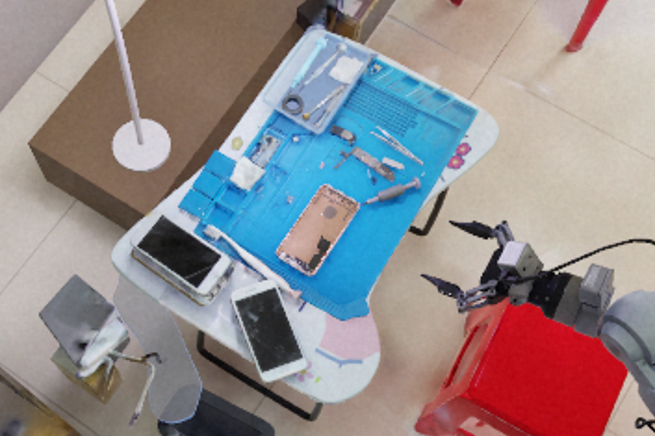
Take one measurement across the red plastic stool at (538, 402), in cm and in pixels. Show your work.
Physical size ~ 30.8 cm
Edge pixels: (452, 360), (602, 434)
Size in the image = sqrt((602 - 452)**2 + (434 - 360)**2) = 167 px
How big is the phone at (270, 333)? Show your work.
Physical size ~ 15.5 cm
Edge pixels: (252, 285), (286, 376)
Size in the image = sqrt((286 - 252)**2 + (376 - 285)**2) = 97 px
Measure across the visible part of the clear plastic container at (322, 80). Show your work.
Physical size ~ 12.7 cm
Edge pixels: (287, 57), (346, 96)
Size in the image = sqrt((346 - 287)**2 + (96 - 57)**2) = 71 px
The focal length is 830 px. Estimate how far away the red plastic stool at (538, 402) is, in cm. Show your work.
Distance = focal length * physical size / size in the image = 830 * 30.8 / 167 = 153.1 cm
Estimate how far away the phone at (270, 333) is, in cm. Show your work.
Distance = focal length * physical size / size in the image = 830 * 15.5 / 97 = 132.6 cm
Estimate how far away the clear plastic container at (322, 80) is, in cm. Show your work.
Distance = focal length * physical size / size in the image = 830 * 12.7 / 71 = 148.5 cm
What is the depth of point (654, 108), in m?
1.911
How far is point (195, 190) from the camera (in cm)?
140.9
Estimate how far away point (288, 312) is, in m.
1.334
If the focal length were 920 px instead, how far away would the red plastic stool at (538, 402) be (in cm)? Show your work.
Distance = focal length * physical size / size in the image = 920 * 30.8 / 167 = 169.7 cm
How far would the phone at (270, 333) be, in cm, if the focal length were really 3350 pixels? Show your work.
Distance = focal length * physical size / size in the image = 3350 * 15.5 / 97 = 535.3 cm
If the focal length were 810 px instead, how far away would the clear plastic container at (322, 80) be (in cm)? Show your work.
Distance = focal length * physical size / size in the image = 810 * 12.7 / 71 = 144.9 cm
